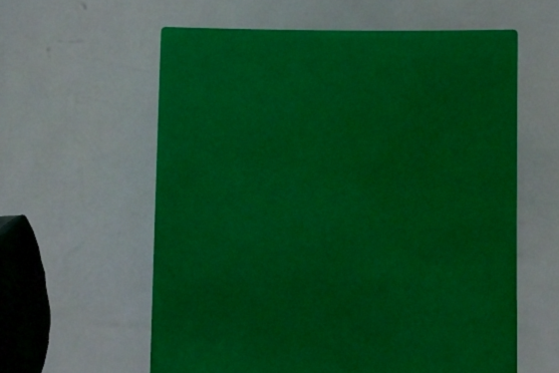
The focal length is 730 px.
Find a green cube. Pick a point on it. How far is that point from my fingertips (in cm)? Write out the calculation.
Where the fingertips would meet: pixel (337, 268), depth: about 10.9 cm
Green cube: pixel (301, 144), depth: about 10.0 cm
Ahead = object depth - fingertip depth = 10.0 - 10.9 = -0.9 cm
Right of the fingertips: about -0.5 cm
Down from the fingertips: about -1.8 cm
Total distance = sqrt(ahead^2 + right^2 + down^2) = sqrt((-0.9)^2 + (-0.5)^2 + (-1.8)^2) = 2.1 cm
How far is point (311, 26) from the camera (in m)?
0.25
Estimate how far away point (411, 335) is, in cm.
9.8
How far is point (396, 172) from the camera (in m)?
0.10
